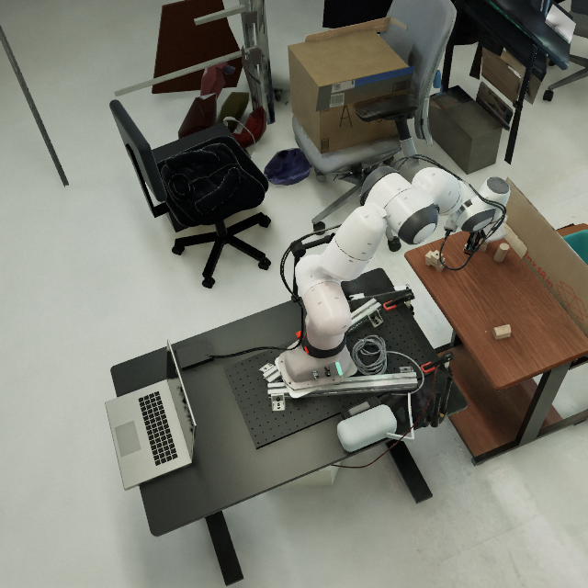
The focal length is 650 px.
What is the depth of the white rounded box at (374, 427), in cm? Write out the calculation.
Physical span ≈ 17.2 cm
Edges: (340, 442), (395, 419)
Span in the image = √((395 - 340)² + (442 - 419)²) = 60 px
Depth = focal length × physical span / span in the image = 650 × 17.2 / 60 = 186.3 cm
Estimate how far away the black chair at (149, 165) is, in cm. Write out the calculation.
Physical span ≈ 56.5 cm
Edges: (116, 99), (177, 221)
Span in the image = √((177 - 116)² + (221 - 99)²) = 136 px
Depth = focal length × physical span / span in the image = 650 × 56.5 / 136 = 270.0 cm
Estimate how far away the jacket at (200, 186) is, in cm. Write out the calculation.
Physical span ≈ 34.8 cm
Edges: (171, 199), (243, 169)
Span in the image = √((243 - 171)² + (199 - 169)²) = 78 px
Depth = focal length × physical span / span in the image = 650 × 34.8 / 78 = 290.0 cm
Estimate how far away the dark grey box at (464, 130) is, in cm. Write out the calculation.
Physical span ≈ 51.0 cm
Edges: (431, 94), (495, 162)
Span in the image = √((495 - 431)² + (162 - 94)²) = 93 px
Depth = focal length × physical span / span in the image = 650 × 51.0 / 93 = 356.5 cm
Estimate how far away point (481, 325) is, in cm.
208.5
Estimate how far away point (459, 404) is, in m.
1.98
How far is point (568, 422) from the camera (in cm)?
259.8
